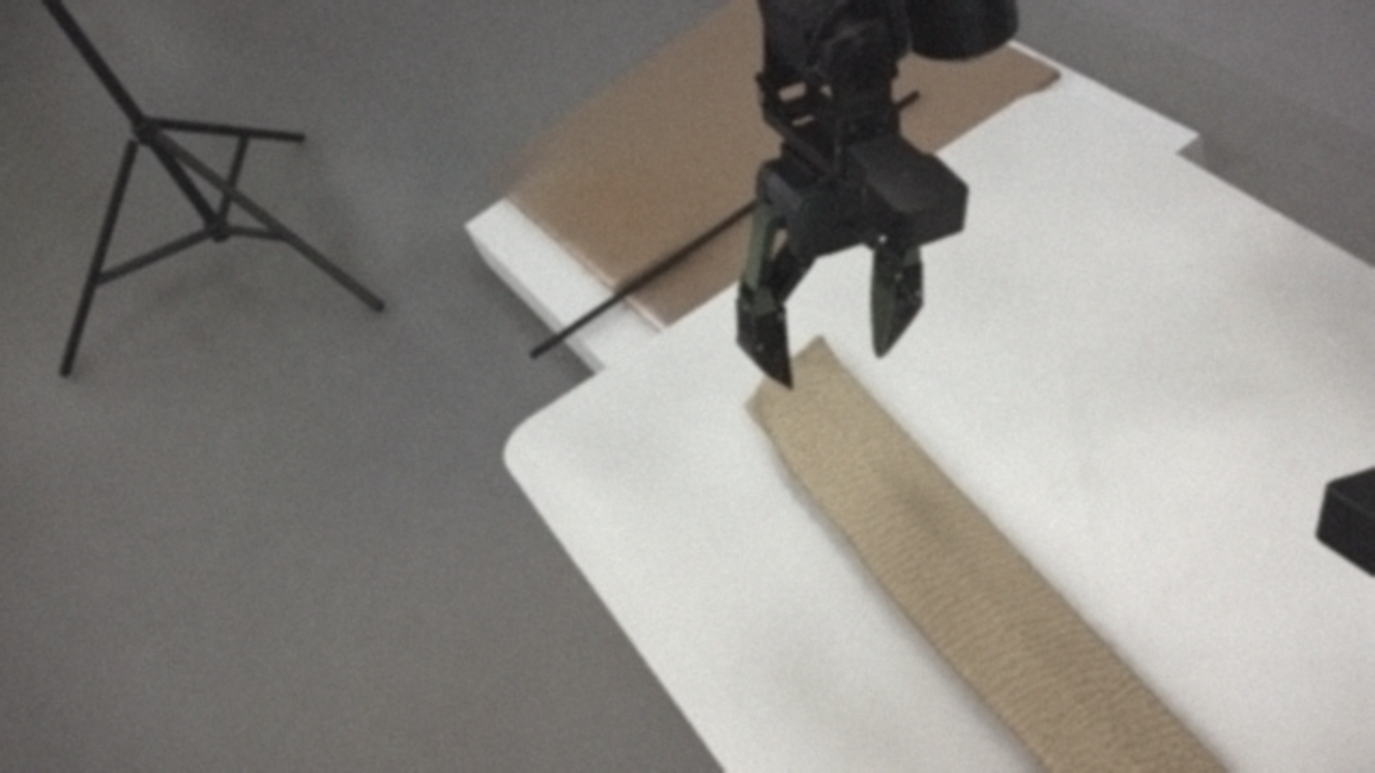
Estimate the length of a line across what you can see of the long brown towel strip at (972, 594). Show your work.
True size ≈ 9.0 cm
Opposite edges: (926, 639), (1019, 551)
Size in pixels = √((1019 - 926)² + (639 - 551)²) = 128 px
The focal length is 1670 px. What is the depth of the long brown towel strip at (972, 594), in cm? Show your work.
Distance = focal length · true size / size in pixels = 1670 · 9.0 / 128 = 117.4 cm
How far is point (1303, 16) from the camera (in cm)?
263.8
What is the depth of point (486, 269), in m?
2.95
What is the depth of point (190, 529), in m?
2.75
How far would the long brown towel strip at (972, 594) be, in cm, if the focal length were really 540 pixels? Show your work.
Distance = focal length · true size / size in pixels = 540 · 9.0 / 128 = 38.0 cm
